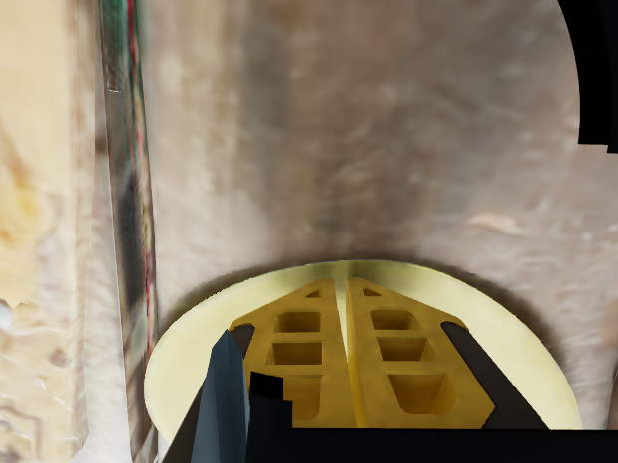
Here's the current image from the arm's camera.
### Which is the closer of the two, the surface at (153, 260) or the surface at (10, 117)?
the surface at (10, 117)

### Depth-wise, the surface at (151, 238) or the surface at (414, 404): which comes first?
I'd say the surface at (414, 404).

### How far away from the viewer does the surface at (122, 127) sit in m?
Roughly 0.101 m from the viewpoint.

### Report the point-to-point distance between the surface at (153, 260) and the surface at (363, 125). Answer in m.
Looks like 0.107 m.

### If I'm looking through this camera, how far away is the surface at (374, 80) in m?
0.082 m or so.

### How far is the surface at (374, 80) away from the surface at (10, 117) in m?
Looks like 0.091 m.

